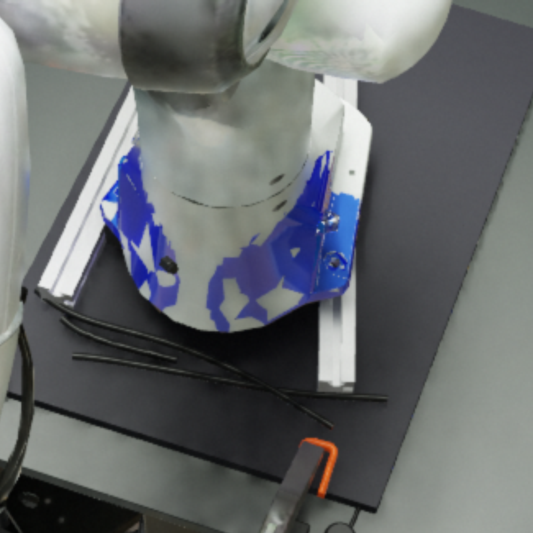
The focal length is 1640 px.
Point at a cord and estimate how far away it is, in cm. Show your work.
Pixel: (117, 345)
Edges: (59, 321), (176, 363)
Size in pixels = √((176 - 59)² + (363 - 321)²) = 124 px
True size ≈ 9.0 cm
Distance = focal length × true size / size in pixels = 1640 × 9.0 / 124 = 119.0 cm
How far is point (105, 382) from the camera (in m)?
1.18
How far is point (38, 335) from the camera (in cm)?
118.9
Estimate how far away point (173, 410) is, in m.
1.17
